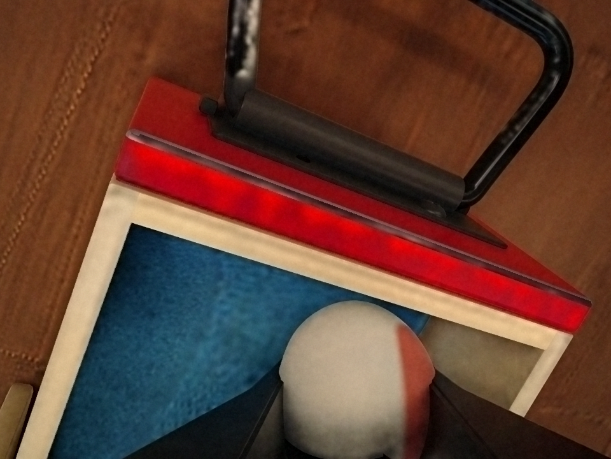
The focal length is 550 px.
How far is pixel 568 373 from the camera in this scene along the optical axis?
259 mm

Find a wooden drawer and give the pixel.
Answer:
[274, 208]

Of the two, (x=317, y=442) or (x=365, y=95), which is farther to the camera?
(x=365, y=95)

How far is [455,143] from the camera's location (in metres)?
0.203

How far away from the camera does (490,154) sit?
15.6 centimetres

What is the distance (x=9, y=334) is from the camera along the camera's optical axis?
0.195 meters

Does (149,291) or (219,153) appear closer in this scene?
(219,153)

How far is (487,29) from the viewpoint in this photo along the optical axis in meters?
0.189

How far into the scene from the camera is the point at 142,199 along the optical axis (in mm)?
100

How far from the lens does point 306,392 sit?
11.7 cm

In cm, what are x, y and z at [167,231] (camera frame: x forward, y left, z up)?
(10.3, 2.5, 0.0)

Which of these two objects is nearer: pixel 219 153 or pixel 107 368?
pixel 219 153

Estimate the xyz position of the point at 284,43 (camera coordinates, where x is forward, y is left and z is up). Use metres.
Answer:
(0.178, 0.007, 0.060)

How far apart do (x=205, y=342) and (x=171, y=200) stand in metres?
0.074

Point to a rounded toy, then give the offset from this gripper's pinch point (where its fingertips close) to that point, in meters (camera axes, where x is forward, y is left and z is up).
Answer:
[345,368], offset (-0.031, 0.005, 0.011)

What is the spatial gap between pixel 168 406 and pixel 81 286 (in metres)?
0.074

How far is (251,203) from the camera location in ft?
0.346

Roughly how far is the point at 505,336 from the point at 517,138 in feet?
0.194

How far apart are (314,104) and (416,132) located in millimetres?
40
